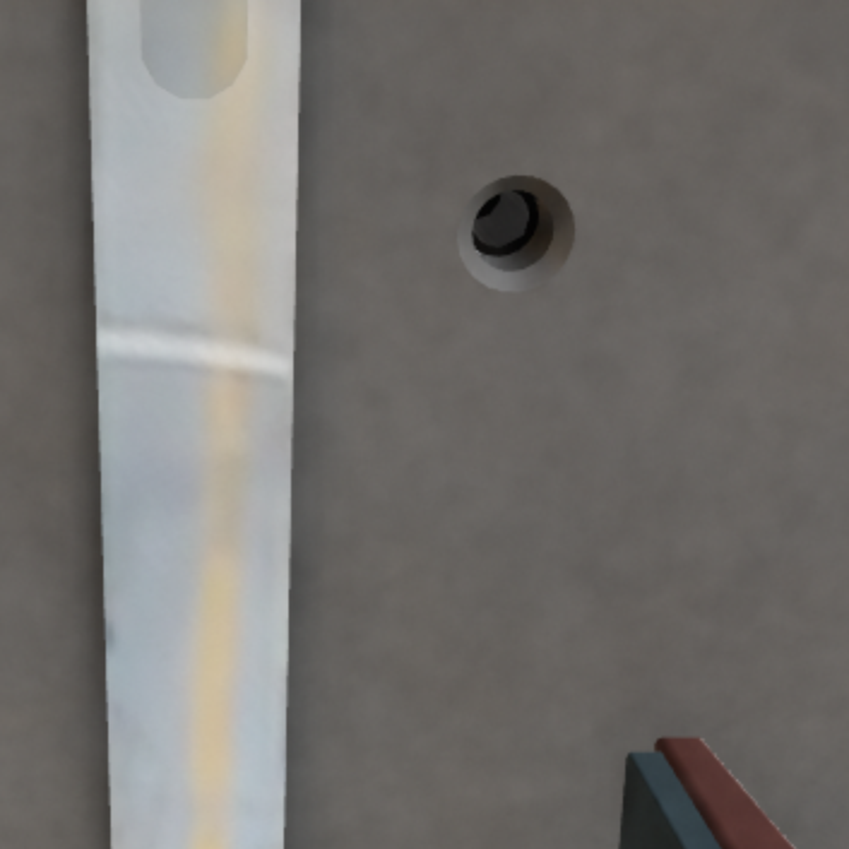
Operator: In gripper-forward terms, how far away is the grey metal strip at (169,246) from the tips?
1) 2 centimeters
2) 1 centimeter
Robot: 1)
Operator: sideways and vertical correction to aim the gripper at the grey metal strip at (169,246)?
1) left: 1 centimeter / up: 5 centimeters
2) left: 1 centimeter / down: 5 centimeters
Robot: 1)
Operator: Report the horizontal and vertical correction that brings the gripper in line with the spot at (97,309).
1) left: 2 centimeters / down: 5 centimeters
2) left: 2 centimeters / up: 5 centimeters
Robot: 2)
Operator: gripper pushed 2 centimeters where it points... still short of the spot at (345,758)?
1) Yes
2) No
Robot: 1)
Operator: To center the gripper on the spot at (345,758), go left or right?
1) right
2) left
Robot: 1)
